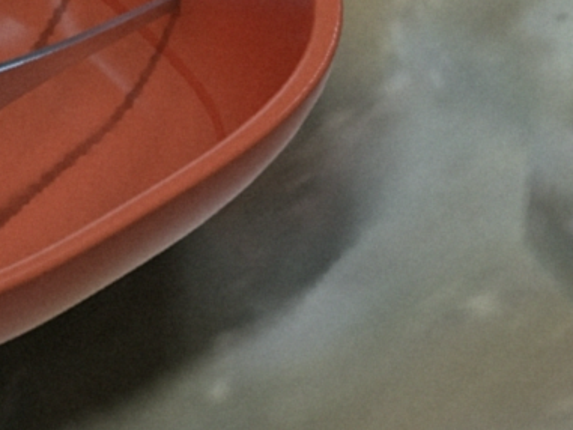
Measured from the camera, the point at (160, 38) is 19 inches away.
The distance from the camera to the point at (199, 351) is 19 inches.
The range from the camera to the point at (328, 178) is 19 inches.
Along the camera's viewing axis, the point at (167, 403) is 18 inches out.
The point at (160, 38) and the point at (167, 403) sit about 2 inches from each other.
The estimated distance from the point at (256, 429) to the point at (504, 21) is 3 inches.
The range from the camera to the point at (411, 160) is 19 inches.
